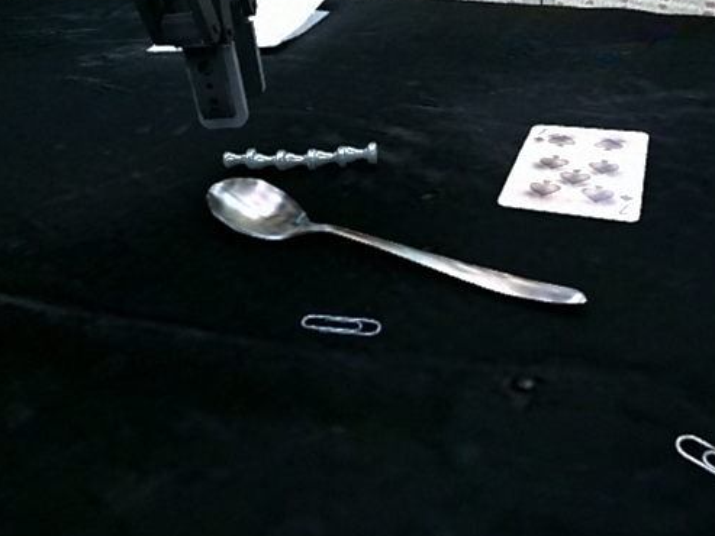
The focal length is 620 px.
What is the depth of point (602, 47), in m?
0.438
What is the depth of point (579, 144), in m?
0.308
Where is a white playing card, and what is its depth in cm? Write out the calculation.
Location: (580, 171)
Endpoints: (516, 162), (642, 178)
Apparent size = √((642 − 516)² + (178 − 162)²) = 127 px
True size ≈ 5.6 cm
Distance from the camera = focal length × true size ÷ apparent size = 620 × 5.6 ÷ 127 = 27.3 cm
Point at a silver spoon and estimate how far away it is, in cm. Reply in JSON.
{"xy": [264, 215], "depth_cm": 27.7}
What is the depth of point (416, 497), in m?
0.155
